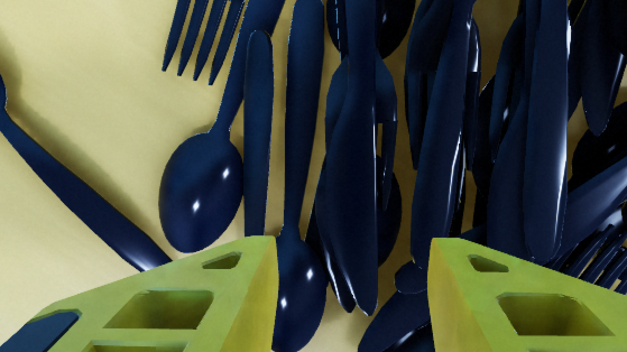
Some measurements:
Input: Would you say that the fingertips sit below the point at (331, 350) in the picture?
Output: No.
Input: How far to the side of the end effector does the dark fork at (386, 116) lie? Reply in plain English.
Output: That's 1.2 centimetres right.
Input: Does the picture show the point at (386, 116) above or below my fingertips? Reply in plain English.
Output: In the picture, the point at (386, 116) is above the fingertips.
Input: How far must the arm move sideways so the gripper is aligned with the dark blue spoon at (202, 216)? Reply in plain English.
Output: It comes to 5.4 centimetres left.
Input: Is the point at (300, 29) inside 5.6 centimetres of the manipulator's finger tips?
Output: no
